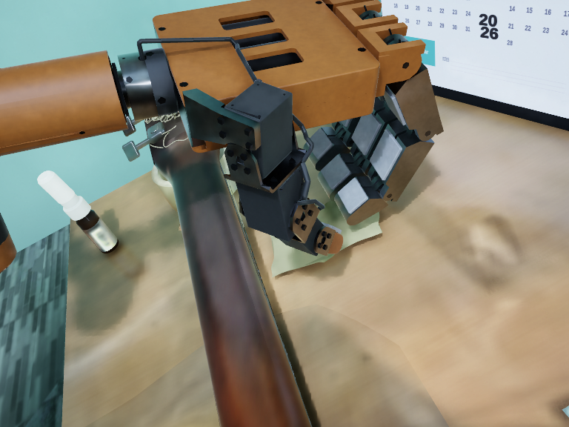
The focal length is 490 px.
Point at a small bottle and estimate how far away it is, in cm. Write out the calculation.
Location: (93, 224)
Edge pixels: (83, 231), (99, 216)
Apparent size = sqrt((99 - 83)**2 + (231 - 216)**2) = 22 px
Physical size ~ 2.3 cm
Depth = focal length * physical size / apparent size = 490 * 2.3 / 22 = 51.2 cm
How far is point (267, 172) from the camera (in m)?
0.279
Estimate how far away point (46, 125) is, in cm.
29.1
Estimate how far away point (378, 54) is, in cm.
30.5
